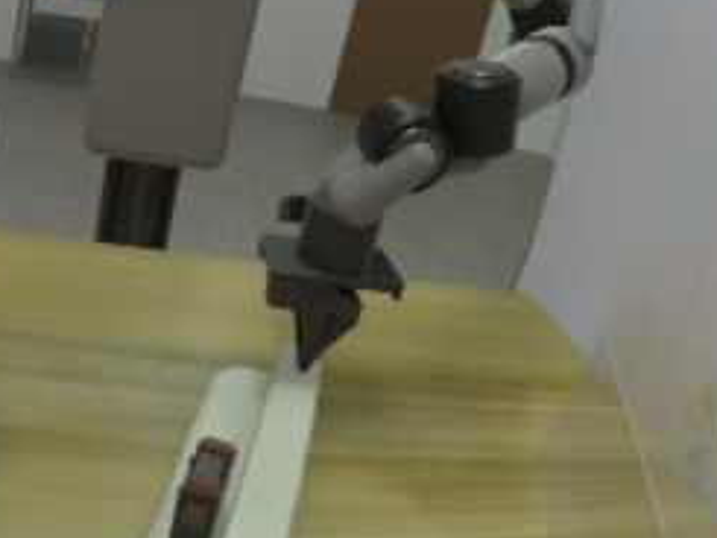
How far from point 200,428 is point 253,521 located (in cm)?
13.2

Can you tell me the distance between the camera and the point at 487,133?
19.72 inches

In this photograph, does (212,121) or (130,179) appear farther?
(130,179)

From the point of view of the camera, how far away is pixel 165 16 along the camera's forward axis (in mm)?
729

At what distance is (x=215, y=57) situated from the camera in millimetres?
766

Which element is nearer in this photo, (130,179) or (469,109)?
(469,109)

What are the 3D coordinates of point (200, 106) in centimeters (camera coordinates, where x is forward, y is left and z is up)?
(78.9, 17.4, 18.0)

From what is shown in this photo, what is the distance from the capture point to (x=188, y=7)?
2.398 feet

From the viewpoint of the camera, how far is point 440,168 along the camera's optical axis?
0.507 metres

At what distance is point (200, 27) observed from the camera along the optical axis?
0.746 meters

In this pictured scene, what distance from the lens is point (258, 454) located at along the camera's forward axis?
488mm

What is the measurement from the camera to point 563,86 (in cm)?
61.6

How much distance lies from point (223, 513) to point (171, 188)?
567mm

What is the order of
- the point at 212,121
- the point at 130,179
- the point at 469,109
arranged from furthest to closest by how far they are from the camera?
the point at 130,179, the point at 212,121, the point at 469,109

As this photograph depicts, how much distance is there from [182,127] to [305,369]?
0.354 m

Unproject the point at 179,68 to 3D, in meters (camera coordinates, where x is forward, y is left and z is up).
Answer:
(0.761, 0.192, 0.218)

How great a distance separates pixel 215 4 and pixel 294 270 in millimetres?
373

